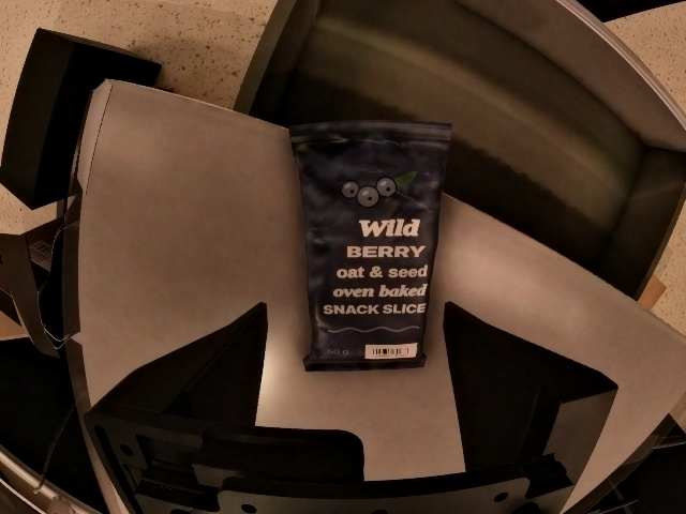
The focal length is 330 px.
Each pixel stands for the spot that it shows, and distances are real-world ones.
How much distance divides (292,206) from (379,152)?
49mm

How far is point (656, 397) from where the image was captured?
0.706ft

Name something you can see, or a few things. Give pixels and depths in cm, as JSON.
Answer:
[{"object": "navy blue snack bar", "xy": [359, 182], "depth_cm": 13.2}]

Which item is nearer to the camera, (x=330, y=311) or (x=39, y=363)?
(x=330, y=311)

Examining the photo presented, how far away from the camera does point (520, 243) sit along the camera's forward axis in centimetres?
15.7

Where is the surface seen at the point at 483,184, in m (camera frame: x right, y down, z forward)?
(0.174, -0.089, 0.376)

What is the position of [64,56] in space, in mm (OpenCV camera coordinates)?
(-639, -462, 464)

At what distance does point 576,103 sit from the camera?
0.33m

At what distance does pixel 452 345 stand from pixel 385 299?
0.139ft

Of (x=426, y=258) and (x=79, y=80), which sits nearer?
(x=426, y=258)

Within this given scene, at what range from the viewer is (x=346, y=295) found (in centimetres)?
15.2

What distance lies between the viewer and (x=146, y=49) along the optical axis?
82.4 centimetres

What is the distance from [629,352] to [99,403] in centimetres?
31.9

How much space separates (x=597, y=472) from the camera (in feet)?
0.86

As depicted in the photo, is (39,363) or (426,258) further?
(39,363)

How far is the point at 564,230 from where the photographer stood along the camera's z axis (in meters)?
0.39

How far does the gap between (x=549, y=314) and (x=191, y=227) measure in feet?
0.69

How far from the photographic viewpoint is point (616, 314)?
0.17 m
